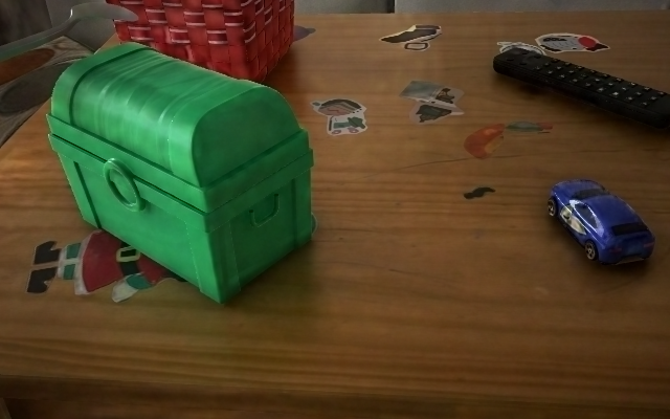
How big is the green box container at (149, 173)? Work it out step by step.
Actual size ≈ 16.2 cm
Edges: (58, 79), (311, 236)
Size in the image = √((311 - 58)² + (236 - 79)²) = 298 px
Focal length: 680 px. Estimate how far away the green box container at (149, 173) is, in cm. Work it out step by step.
Depth = focal length · actual size / size in the image = 680 · 16.2 / 298 = 37.0 cm
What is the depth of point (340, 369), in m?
0.32
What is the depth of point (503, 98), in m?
0.54
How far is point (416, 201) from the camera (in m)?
0.43
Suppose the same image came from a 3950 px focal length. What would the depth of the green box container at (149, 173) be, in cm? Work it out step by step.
Depth = focal length · actual size / size in the image = 3950 · 16.2 / 298 = 214.7 cm
